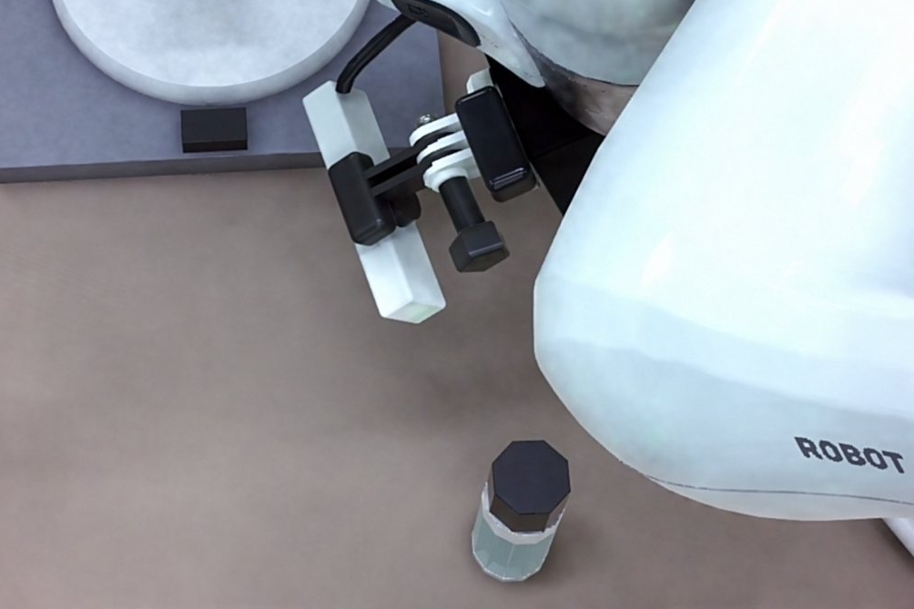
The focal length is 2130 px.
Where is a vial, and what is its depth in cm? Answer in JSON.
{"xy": [514, 557], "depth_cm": 70.4}
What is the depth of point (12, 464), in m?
0.75
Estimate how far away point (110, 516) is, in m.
0.74
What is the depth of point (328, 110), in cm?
67.3
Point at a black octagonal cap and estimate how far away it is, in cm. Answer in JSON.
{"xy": [525, 482], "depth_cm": 66.7}
